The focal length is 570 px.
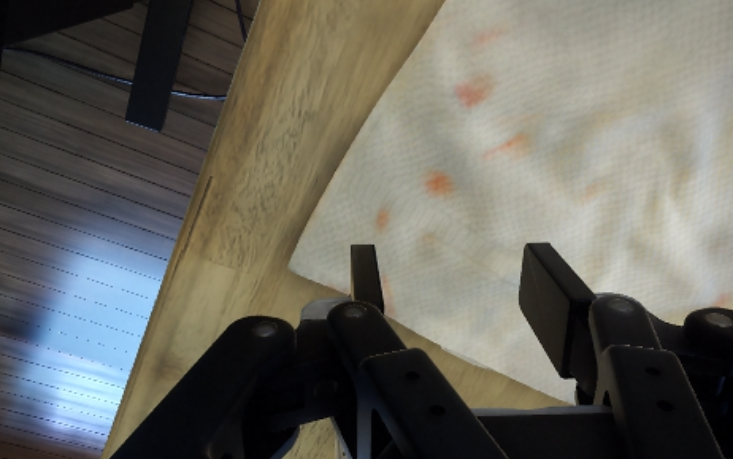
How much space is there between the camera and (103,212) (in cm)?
126.1

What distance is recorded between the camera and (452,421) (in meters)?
0.084

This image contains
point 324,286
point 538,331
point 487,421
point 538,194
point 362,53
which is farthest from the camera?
point 324,286

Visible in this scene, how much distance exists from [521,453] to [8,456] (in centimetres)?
184.8

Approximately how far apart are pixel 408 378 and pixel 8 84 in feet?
4.246

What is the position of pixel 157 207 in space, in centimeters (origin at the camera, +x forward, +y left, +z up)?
(126.6, 46.1, 4.9)

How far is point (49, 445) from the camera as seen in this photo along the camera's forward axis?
1536 millimetres

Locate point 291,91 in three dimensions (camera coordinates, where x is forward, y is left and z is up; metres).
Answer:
(0.294, 0.039, 0.071)

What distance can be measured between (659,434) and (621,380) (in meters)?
0.013

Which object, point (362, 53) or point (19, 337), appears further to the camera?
point (19, 337)

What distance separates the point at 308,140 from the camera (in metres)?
0.306

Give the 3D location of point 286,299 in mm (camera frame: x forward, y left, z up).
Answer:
(348, 49, -42)

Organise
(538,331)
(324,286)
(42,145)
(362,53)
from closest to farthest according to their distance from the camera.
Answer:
(538,331)
(362,53)
(324,286)
(42,145)

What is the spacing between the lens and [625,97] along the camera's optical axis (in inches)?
12.02

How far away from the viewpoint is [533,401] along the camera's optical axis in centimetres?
40.1

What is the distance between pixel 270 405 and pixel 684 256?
32.1 centimetres

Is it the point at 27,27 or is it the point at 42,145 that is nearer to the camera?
the point at 27,27

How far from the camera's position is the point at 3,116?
3.792 feet

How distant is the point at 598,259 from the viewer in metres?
0.350

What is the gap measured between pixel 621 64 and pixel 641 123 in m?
0.035

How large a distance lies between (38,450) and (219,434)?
1773 mm

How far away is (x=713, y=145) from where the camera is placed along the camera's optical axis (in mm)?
323

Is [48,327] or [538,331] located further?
[48,327]
